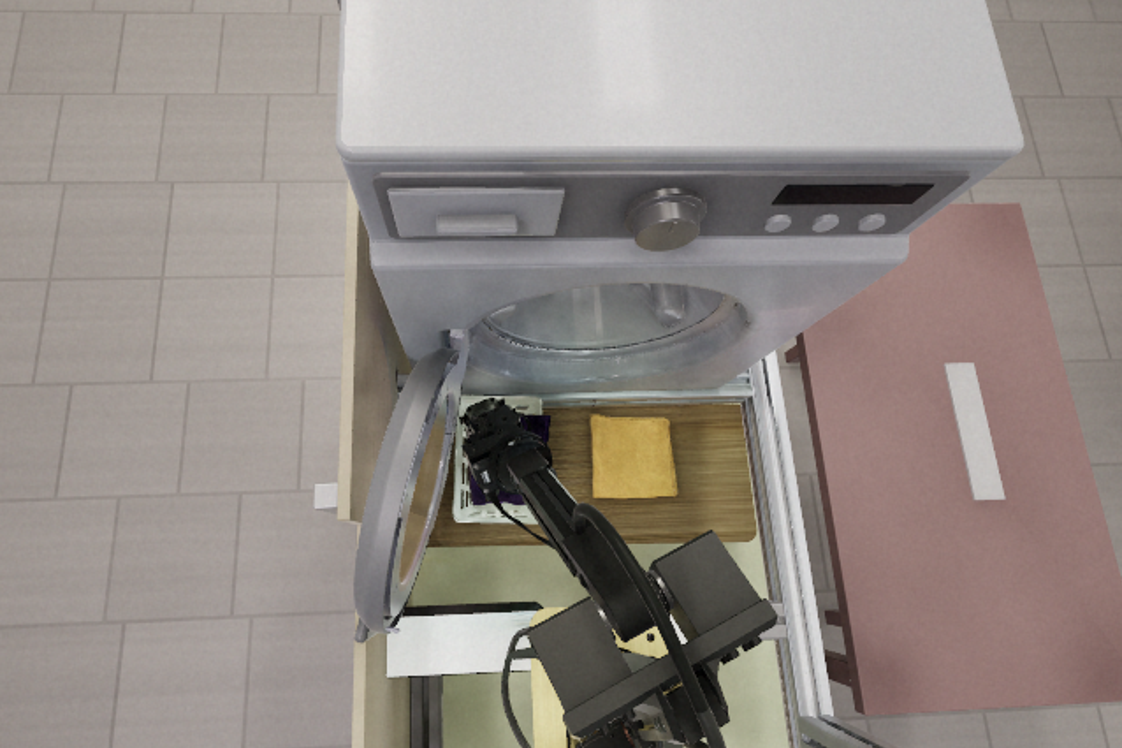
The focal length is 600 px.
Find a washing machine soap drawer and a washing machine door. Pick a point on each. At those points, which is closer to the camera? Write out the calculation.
Washing machine soap drawer: pixel (531, 206), depth ≈ 34.9 cm
Washing machine door: pixel (400, 516), depth ≈ 40.2 cm
Compare the depths: 34.9 < 40.2
Closer to the camera: washing machine soap drawer
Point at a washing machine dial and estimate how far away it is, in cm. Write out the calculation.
Pixel: (662, 208)
Opposite edges: (626, 227), (706, 211)
Size in the image = sqrt((706 - 626)^2 + (227 - 211)^2) = 82 px
True size ≈ 4.8 cm
Depth = focal length * true size / size in the image = 600 * 4.8 / 82 = 35.1 cm
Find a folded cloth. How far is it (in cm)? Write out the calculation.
Pixel: (625, 453)
Opposite edges: (631, 417), (635, 498)
Size in the image = sqrt((635 - 631)^2 + (498 - 417)^2) = 81 px
True size ≈ 10.0 cm
Depth = focal length * true size / size in the image = 600 * 10.0 / 81 = 74.1 cm
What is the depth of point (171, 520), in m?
1.538
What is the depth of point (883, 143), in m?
0.321
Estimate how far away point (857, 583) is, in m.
0.854
